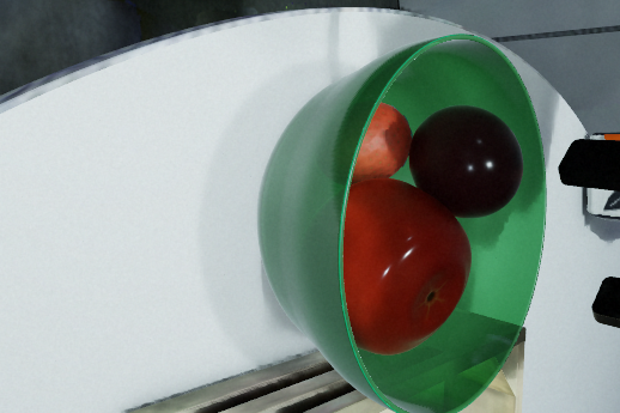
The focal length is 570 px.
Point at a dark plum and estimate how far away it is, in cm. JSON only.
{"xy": [490, 153], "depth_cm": 24.9}
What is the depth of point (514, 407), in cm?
33.6
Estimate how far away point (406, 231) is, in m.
0.226
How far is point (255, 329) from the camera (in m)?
0.261
